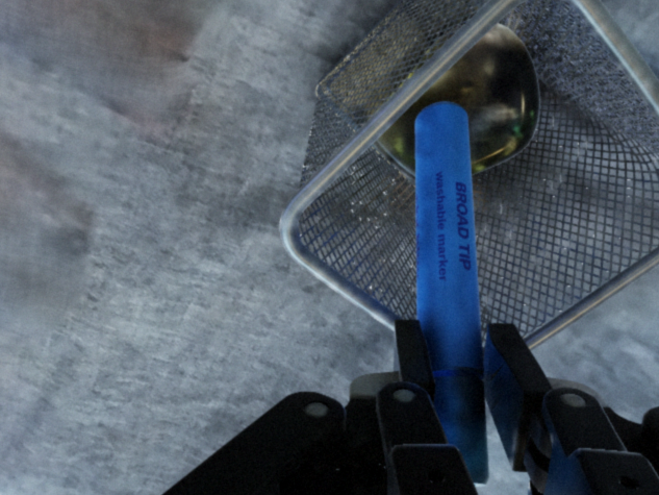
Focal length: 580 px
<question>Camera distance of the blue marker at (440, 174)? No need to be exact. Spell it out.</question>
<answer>eighteen centimetres</answer>
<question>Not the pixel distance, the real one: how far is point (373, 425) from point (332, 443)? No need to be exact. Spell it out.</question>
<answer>one centimetre</answer>
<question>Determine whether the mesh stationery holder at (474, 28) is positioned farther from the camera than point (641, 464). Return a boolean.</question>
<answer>true</answer>
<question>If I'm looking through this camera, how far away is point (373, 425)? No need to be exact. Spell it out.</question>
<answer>twelve centimetres</answer>
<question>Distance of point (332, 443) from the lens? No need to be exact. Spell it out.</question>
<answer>eleven centimetres</answer>
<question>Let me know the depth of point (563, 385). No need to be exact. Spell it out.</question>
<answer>fourteen centimetres</answer>
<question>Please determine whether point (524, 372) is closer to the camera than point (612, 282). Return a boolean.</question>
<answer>true</answer>
